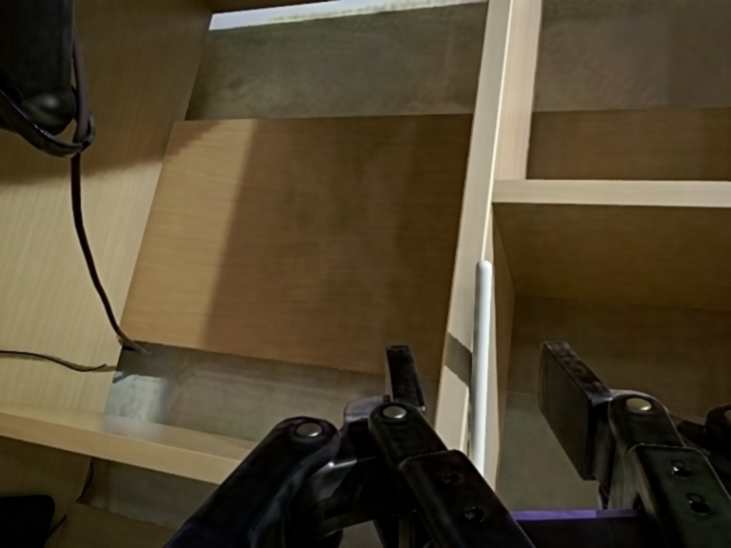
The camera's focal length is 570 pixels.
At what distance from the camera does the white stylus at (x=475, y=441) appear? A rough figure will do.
0.33 metres

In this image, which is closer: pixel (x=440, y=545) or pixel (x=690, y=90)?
Pixel (x=440, y=545)

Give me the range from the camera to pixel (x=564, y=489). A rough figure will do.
0.55 metres

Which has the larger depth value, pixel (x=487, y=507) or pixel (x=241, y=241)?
Pixel (x=241, y=241)

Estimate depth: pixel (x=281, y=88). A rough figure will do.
0.81 metres

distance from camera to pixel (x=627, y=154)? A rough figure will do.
0.57 metres

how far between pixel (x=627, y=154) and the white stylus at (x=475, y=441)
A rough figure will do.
0.38 metres

